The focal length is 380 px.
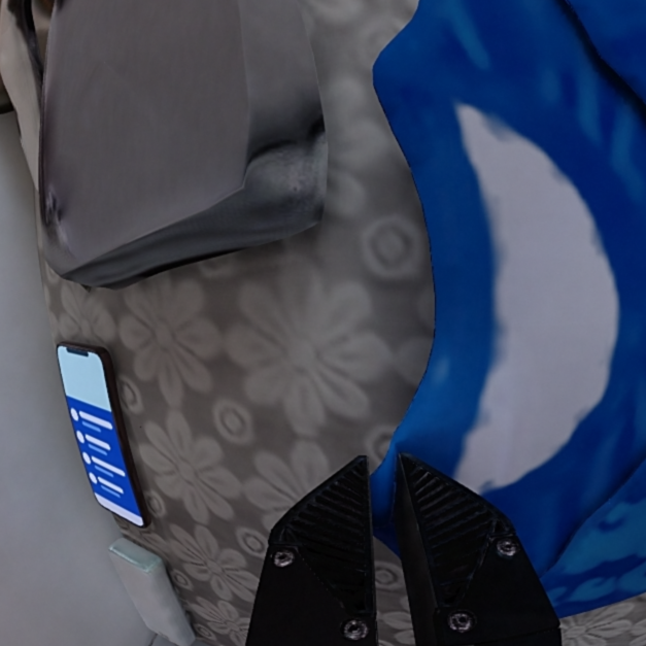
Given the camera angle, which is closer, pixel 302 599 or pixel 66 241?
pixel 302 599

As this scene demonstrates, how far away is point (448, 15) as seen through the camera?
0.10 meters

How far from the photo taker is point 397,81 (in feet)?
0.37

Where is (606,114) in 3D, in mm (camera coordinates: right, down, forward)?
(105, -80, 102)

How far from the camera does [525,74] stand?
0.10 m

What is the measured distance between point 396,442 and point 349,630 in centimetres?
6.9

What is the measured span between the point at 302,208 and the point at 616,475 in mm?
182

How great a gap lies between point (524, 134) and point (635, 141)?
0.166 ft

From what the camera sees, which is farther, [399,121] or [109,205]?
[109,205]

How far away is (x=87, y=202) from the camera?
153mm

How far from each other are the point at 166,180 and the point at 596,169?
0.16 m

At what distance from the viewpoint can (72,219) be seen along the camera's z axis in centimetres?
16.0

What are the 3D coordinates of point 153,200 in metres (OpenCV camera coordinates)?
(-0.068, -0.048, 0.137)

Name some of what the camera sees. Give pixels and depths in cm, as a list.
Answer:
- white power bank [156,583]: 28.4 cm
- smartphone [85,405]: 27.3 cm

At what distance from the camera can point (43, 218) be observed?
0.561 ft

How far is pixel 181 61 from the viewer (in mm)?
121

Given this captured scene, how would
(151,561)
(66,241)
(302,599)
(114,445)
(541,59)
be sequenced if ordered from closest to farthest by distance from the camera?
(302,599)
(541,59)
(66,241)
(114,445)
(151,561)

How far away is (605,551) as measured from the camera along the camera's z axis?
0.13 meters
